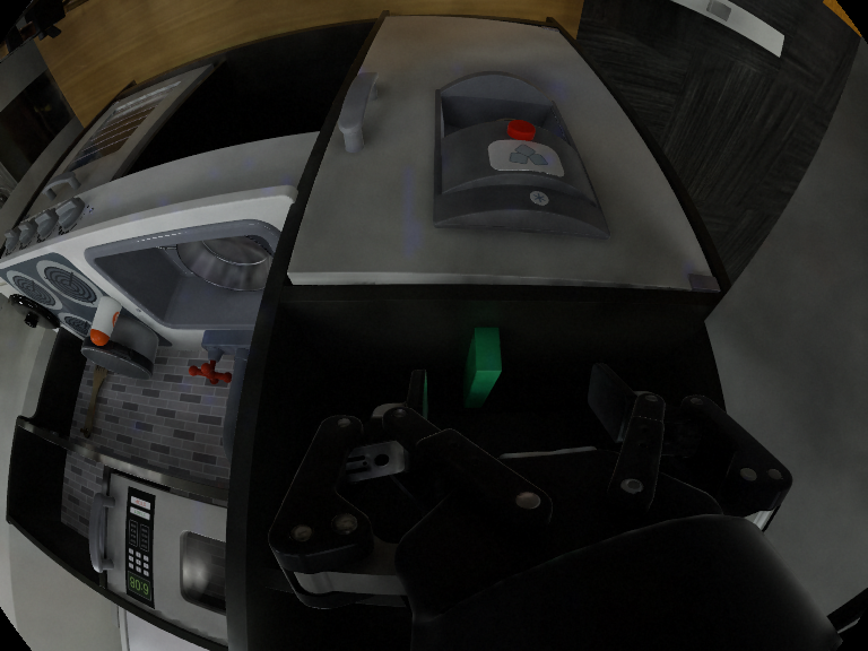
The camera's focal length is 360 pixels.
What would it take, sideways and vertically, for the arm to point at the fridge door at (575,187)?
right by 2 inches, up by 4 inches
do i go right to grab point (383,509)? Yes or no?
no
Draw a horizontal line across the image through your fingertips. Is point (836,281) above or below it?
above
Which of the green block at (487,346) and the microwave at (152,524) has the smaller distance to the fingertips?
the green block
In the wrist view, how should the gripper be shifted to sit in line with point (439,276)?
left by 1 inch, up by 2 inches
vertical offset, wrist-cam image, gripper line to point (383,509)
down by 10 inches
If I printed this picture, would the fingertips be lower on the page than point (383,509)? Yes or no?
no
